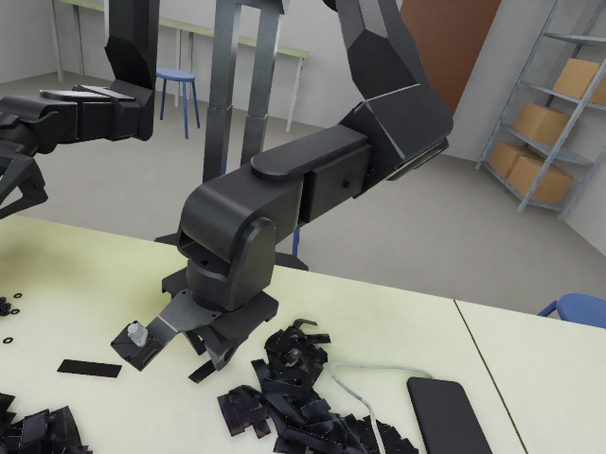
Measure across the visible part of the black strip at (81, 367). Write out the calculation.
Real span ≈ 5.9 cm
Opposite edges: (59, 365), (119, 371)
Span in pixels = √((119 − 59)² + (371 − 365)²) = 60 px
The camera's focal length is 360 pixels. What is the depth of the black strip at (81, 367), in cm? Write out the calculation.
Depth = focal length × real span ÷ span in pixels = 360 × 5.9 ÷ 60 = 35.4 cm
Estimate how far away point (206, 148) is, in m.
0.916
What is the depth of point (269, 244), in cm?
30.9
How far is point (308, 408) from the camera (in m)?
0.370
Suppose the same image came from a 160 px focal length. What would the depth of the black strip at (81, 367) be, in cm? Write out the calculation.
Depth = focal length × real span ÷ span in pixels = 160 × 5.9 ÷ 60 = 15.7 cm
